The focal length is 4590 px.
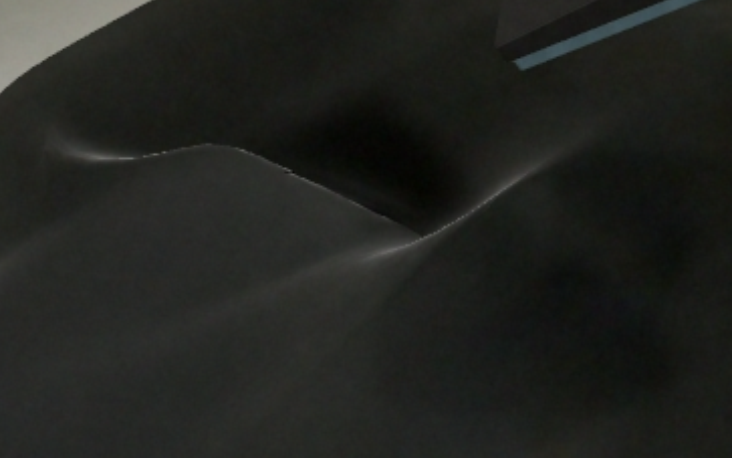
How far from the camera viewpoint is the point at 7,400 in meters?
0.88

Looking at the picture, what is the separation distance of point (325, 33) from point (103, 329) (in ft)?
0.33

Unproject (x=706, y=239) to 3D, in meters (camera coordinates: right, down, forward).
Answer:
(0.064, 0.002, 0.865)

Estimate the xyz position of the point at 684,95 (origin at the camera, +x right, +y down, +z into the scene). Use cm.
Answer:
(6.1, -2.6, 88.8)

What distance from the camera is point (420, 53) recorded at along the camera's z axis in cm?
93.2

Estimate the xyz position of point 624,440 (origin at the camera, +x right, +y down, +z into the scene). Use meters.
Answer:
(0.047, 0.038, 0.830)

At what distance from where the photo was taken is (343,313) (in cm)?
85.9

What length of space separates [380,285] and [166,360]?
4.5cm

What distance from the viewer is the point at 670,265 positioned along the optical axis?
86.0 cm

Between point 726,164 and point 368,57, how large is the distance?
0.10 m

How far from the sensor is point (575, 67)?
90.9 centimetres

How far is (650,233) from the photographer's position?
34.05 inches

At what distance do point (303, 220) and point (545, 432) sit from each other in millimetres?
93

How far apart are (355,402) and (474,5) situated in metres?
0.13

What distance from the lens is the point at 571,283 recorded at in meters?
0.86

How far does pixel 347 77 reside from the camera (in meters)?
0.94

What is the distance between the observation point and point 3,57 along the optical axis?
113.5 centimetres
